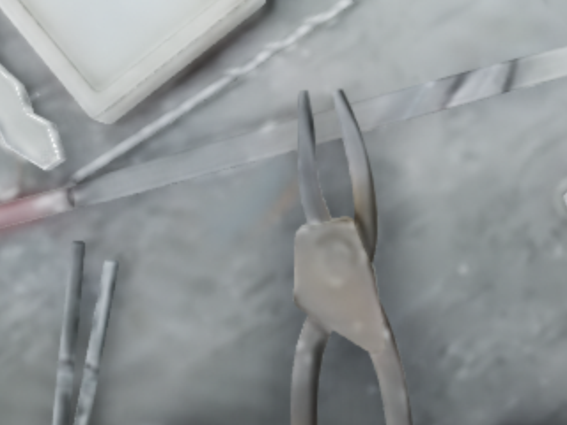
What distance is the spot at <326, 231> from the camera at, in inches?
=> 3.1 in
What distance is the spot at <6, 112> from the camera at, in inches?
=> 3.3 in
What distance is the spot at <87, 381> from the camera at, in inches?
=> 3.5 in
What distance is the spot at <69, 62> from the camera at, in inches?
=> 3.0 in
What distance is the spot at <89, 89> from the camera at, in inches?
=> 3.0 in
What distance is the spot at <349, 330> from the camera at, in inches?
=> 3.1 in
